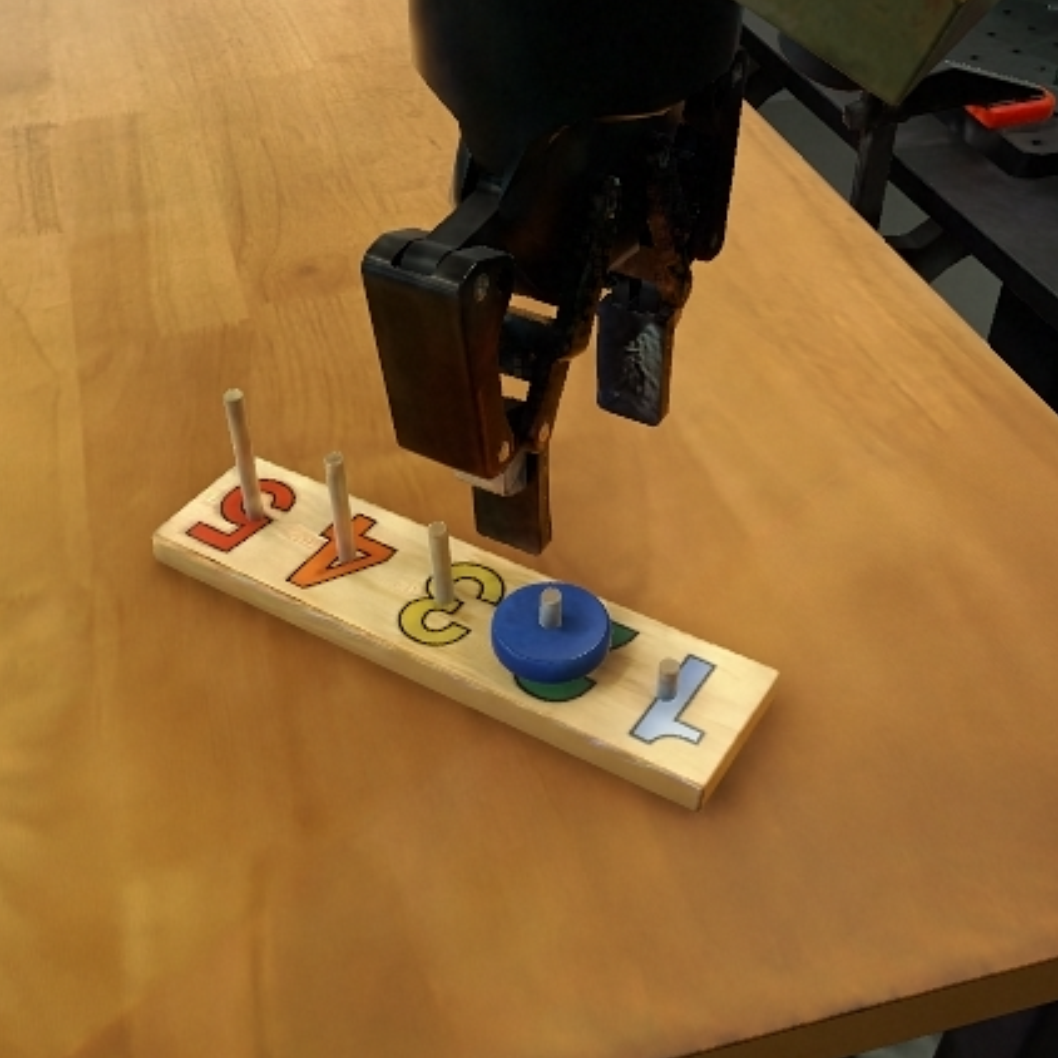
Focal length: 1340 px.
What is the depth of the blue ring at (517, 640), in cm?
41.7
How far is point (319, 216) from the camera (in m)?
0.665
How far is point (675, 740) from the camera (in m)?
0.397
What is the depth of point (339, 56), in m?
0.812
